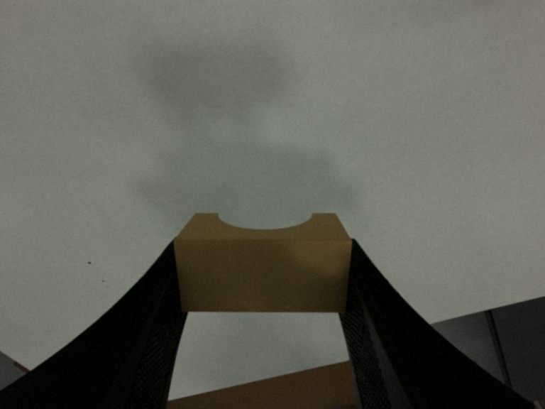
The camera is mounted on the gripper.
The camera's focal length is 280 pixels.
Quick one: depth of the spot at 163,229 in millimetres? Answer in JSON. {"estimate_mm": 228}
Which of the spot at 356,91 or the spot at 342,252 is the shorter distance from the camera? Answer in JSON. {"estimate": "spot at 342,252"}
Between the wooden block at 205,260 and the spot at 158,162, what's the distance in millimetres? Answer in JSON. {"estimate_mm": 127}
